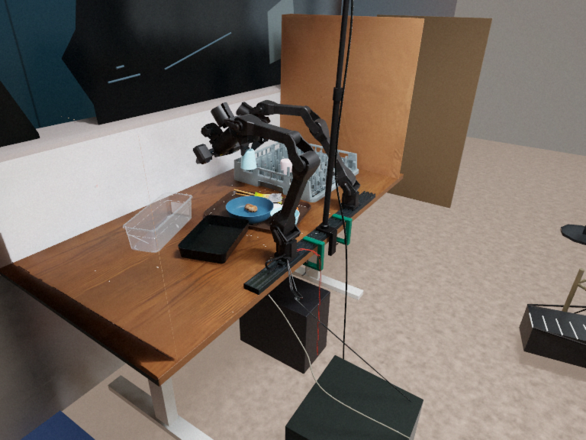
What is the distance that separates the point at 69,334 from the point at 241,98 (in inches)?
53.96

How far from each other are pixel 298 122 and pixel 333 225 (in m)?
0.99

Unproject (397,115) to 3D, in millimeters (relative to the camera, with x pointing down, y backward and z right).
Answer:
(-523, -2034, 523)

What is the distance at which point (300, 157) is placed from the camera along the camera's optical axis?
1180 millimetres

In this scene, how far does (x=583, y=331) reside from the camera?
1.87 m

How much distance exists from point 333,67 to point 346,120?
284 millimetres

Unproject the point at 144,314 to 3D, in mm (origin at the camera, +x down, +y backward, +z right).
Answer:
(274, -1179, -432)

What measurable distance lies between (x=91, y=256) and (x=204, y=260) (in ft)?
1.34

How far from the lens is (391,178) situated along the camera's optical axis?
2.16 metres

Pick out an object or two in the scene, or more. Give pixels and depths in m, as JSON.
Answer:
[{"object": "blue plate", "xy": [266, 205], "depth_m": 1.769}, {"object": "black bin", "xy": [220, 247], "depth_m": 1.505}, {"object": "clear plastic bin", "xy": [174, 218], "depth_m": 1.543}, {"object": "light blue cup", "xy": [248, 156], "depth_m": 1.871}]

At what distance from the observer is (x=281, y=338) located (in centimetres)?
192.7

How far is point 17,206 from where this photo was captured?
1361mm

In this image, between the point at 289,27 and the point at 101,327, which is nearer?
the point at 101,327

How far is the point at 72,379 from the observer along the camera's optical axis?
174.3cm

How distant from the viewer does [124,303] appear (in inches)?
48.00

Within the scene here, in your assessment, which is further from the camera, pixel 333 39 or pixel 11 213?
pixel 333 39

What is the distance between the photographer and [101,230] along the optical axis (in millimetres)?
1608

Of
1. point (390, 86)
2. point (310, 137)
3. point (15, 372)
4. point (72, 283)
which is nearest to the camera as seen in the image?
point (72, 283)
